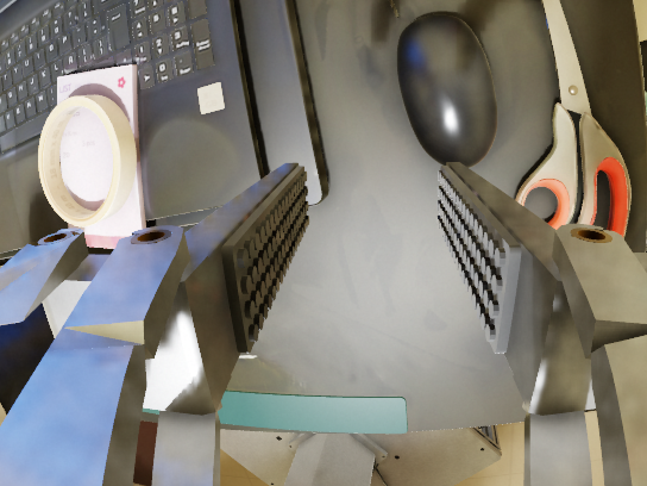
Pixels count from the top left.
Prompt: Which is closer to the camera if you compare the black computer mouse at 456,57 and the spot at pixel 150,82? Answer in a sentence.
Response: Pretty sure it's the black computer mouse at 456,57.

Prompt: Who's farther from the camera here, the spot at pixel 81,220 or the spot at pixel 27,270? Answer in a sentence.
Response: It would be the spot at pixel 81,220.

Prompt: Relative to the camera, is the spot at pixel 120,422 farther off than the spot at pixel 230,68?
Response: No

